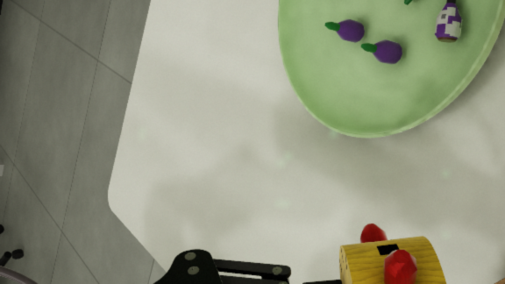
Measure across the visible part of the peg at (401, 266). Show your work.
Actual size ~ 1.2 cm
Edges: (384, 266), (417, 266)
Apparent size = 417 - 384 = 33 px
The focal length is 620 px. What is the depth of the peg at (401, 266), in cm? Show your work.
Depth = focal length * actual size / apparent size = 620 * 1.2 / 33 = 22.5 cm
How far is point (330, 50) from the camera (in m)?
0.472
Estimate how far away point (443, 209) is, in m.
0.390
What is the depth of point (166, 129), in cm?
66.3
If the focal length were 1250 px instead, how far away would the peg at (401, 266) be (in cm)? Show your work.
Depth = focal length * actual size / apparent size = 1250 * 1.2 / 33 = 45.5 cm
